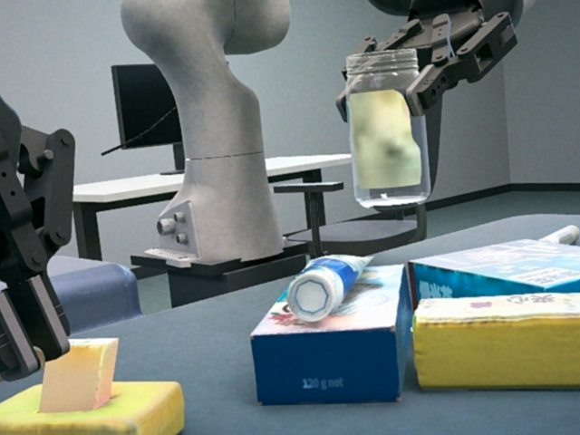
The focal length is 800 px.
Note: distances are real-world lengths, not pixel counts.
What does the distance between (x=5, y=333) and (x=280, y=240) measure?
782mm

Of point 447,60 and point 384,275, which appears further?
point 384,275

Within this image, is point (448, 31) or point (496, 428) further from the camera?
point (448, 31)

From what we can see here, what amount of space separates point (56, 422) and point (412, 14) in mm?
430

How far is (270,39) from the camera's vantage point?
1123mm

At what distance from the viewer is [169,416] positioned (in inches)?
19.31

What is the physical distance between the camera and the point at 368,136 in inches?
22.70

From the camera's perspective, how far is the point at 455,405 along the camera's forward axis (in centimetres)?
50.8

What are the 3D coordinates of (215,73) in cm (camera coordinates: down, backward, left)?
(-18.6, -104.2, 9.7)

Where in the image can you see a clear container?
(382, 170)

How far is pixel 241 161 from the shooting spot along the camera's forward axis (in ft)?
3.510

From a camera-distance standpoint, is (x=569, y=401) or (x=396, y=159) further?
(x=396, y=159)

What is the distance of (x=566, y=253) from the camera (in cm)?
68.8

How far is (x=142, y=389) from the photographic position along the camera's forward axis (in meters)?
0.504

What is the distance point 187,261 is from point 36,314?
71.2 cm

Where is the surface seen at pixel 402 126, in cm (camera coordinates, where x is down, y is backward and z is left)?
(-6.5, -57.2, -8.0)

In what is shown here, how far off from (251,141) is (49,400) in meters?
0.632

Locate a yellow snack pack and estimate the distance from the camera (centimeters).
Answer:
[475,358], 52.4 centimeters

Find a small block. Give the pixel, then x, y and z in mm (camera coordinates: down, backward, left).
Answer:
(90,383), at (99, -481, 120)

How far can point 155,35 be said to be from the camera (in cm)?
100.4
